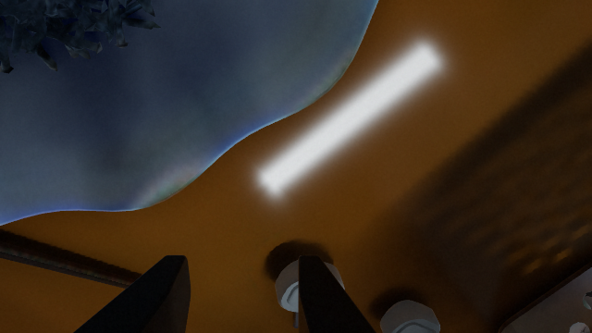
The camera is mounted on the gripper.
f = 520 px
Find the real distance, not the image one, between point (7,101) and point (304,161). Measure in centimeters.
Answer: around 7.9 cm
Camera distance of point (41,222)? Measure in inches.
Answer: around 5.9 in
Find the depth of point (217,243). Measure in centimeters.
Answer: around 16.6 cm
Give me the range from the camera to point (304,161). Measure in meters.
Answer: around 0.154 m
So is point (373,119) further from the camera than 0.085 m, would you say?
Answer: yes
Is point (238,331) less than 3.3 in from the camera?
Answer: no
